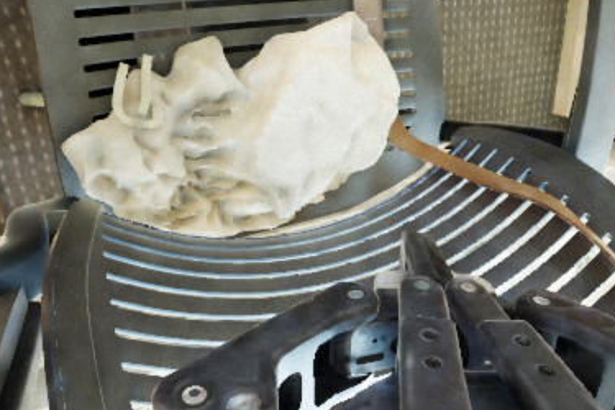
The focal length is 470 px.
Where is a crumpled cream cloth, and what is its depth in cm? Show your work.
Position in the image: (271, 115)
Edge pixels: (70, 163), (396, 104)
Size in pixels = sqrt((396 - 70)**2 + (163 - 104)**2) = 331 px
Actual size ~ 35.0 cm
Distance from the camera = focal length * actual size / size in pixels = 470 * 35.0 / 331 = 49.7 cm
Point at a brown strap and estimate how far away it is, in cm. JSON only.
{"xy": [460, 169], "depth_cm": 49.1}
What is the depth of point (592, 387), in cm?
11.9
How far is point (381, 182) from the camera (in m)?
0.699
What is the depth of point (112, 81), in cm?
48.5
